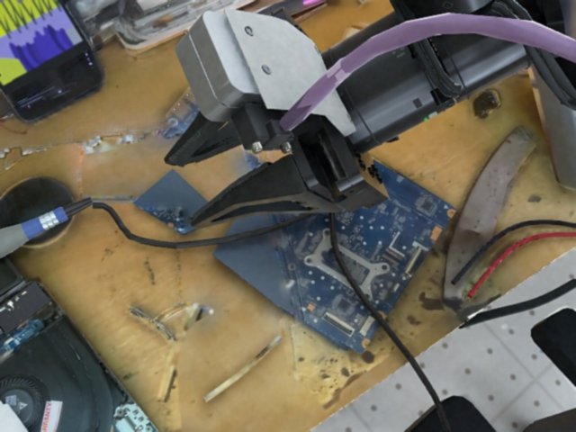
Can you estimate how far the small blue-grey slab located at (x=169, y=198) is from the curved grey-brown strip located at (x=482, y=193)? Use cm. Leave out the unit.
26.0
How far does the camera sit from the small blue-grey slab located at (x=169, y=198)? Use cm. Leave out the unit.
55.4
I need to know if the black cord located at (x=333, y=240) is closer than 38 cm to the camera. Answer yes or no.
No
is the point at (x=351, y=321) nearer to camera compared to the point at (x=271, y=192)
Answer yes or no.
No
